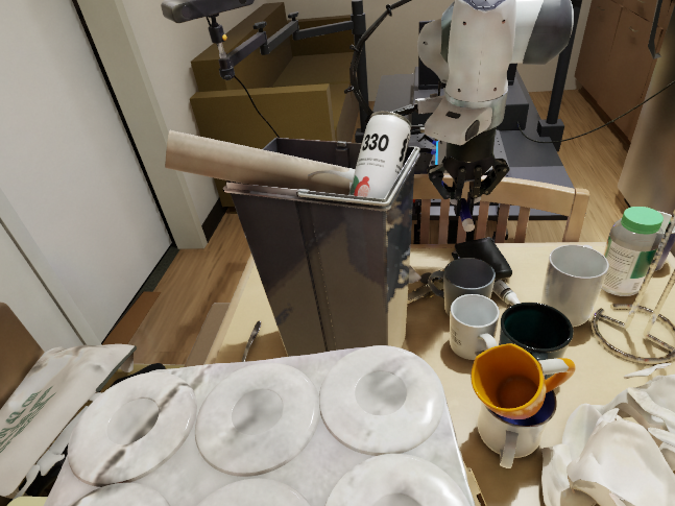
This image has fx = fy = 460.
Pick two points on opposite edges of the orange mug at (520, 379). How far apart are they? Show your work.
Real span ~ 8.3 cm
Edges: (510, 418), (528, 352)
Span in pixels = sqrt((528 - 510)**2 + (418 - 352)**2) = 68 px
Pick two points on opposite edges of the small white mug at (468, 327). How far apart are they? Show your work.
Real span ~ 7.5 cm
Edges: (449, 327), (497, 327)
Span in pixels = 497 - 449 = 48 px
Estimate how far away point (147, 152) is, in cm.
213.5
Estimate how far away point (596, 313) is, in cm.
80.9
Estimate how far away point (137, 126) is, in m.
2.055
